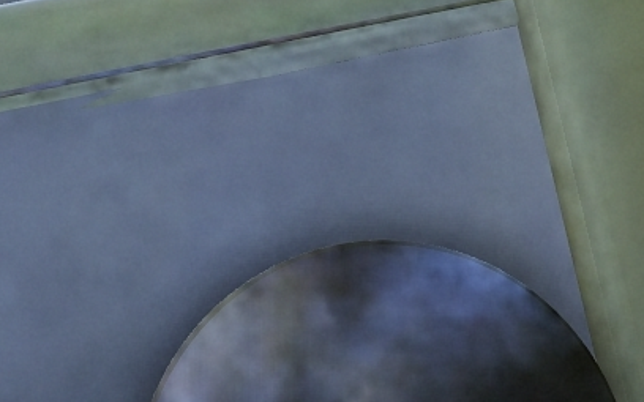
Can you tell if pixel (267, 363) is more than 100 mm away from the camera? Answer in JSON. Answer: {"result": true}
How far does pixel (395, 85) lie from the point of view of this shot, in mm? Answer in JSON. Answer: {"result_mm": 219}
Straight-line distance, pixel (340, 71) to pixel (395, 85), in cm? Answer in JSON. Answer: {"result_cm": 1.0}
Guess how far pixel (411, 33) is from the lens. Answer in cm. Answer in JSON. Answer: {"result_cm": 22.0}
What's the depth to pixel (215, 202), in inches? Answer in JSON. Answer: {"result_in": 8.4}
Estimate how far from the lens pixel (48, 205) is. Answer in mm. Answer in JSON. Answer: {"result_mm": 207}
